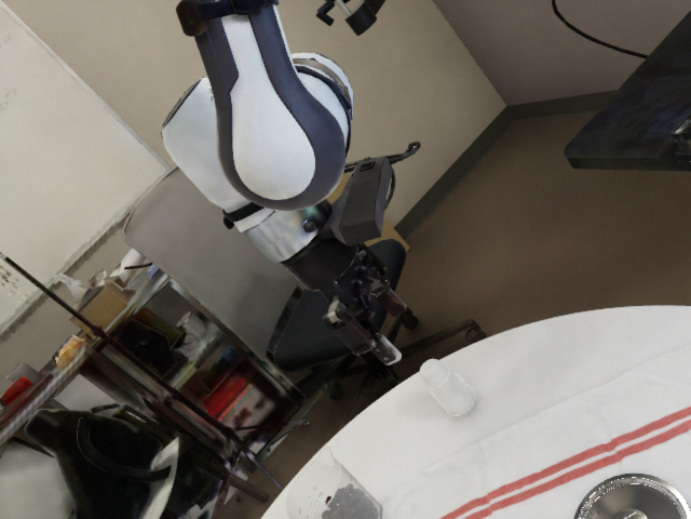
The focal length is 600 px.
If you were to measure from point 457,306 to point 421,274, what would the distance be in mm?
395

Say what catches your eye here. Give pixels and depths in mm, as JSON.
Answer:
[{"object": "dark thin pole", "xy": [96, 327], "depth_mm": 1900}, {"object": "black bag", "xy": [86, 443], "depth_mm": 1806}, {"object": "white small bottle", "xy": [437, 383], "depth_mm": 703}, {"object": "red container", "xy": [228, 399], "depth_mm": 2341}]

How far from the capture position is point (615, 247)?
1.895 m

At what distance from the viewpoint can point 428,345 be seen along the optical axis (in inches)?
78.86

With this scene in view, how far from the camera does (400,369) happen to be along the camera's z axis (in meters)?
2.222

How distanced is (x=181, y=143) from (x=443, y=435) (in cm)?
45.2

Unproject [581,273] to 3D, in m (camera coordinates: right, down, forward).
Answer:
(0.761, 0.044, 1.919)

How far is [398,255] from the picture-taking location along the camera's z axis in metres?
1.840

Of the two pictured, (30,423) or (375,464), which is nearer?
(375,464)

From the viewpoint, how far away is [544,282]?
2009 millimetres

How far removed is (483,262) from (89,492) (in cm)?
160.3

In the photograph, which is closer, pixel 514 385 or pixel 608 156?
pixel 608 156

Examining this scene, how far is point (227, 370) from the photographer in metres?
2.479

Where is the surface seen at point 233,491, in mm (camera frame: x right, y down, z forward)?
(-447, 926, 2378)

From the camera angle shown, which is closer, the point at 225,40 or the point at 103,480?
the point at 225,40

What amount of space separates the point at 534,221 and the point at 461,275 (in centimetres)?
35.3

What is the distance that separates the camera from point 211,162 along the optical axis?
548 mm

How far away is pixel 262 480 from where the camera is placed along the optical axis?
2313mm
